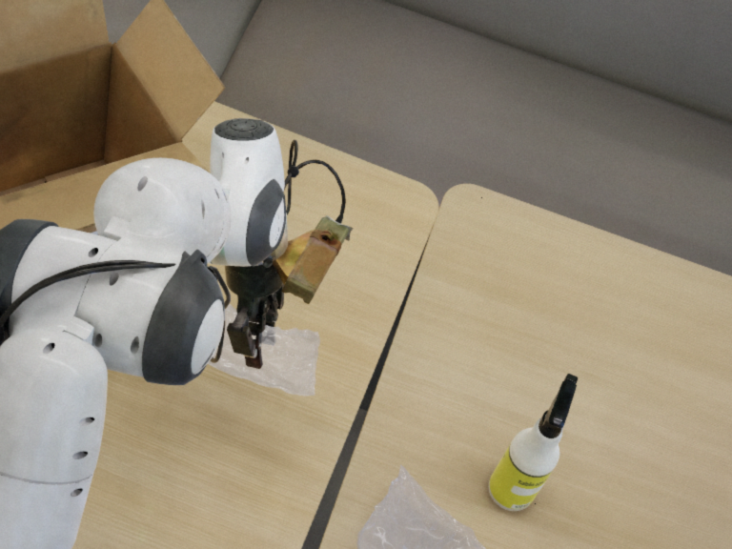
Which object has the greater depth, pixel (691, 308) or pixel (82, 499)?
Pixel (691, 308)

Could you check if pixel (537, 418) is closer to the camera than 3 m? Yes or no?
Yes

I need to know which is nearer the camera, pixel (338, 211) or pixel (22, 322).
Pixel (22, 322)

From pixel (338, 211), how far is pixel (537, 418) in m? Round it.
0.5 m

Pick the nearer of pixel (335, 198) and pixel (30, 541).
Pixel (30, 541)

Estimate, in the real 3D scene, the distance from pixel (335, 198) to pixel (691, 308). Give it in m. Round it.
0.6 m

